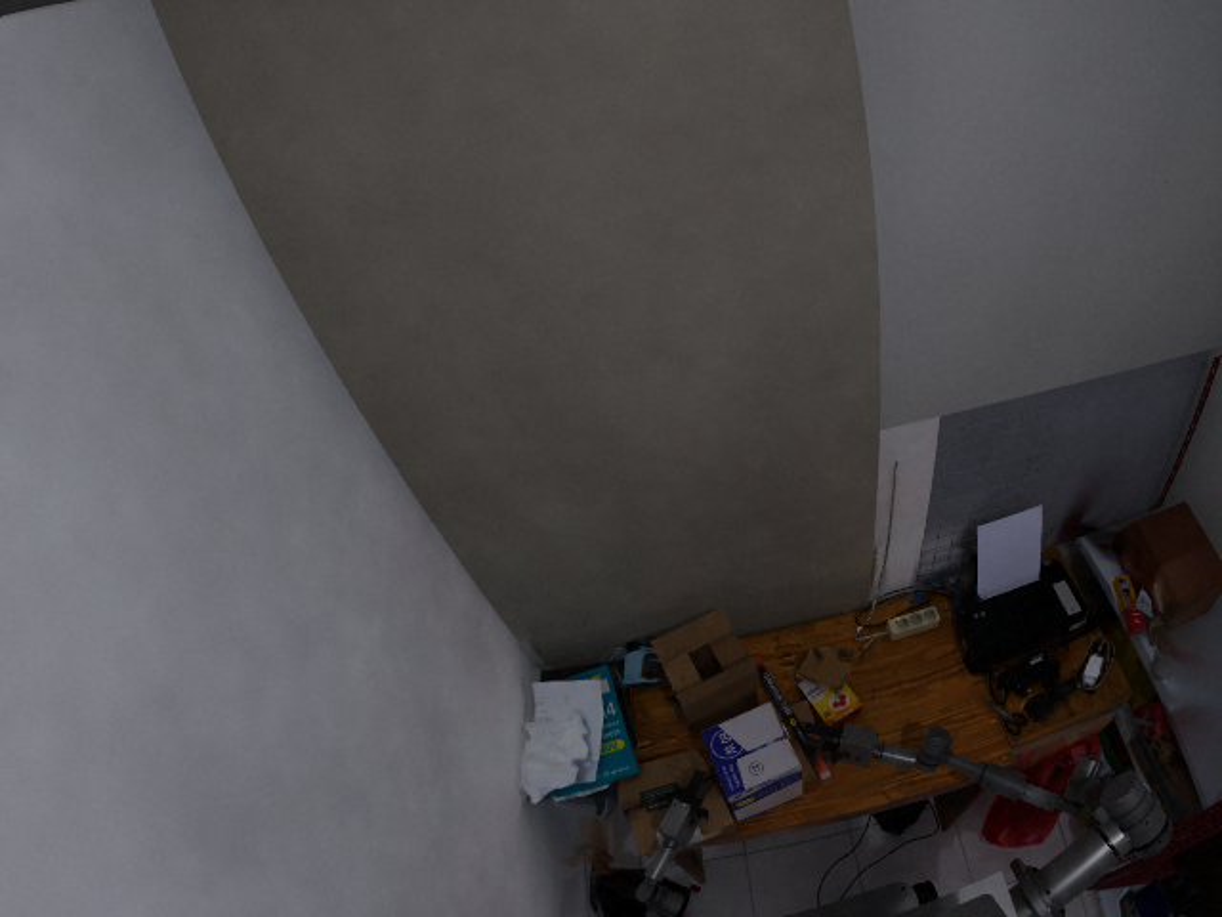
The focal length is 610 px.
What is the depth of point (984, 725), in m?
1.306
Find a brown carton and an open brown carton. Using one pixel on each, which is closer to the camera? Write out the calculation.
Brown carton: at (1179, 597), depth ≈ 108.2 cm
Open brown carton: at (718, 677), depth ≈ 136.2 cm
Compare the depths: 108.2 < 136.2
Closer: brown carton
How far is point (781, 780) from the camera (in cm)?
120.3
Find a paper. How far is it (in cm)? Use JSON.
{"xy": [1007, 551], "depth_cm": 142.7}
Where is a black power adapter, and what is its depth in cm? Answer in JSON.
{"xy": [1039, 661], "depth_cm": 132.6}
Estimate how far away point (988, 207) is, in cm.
90.4
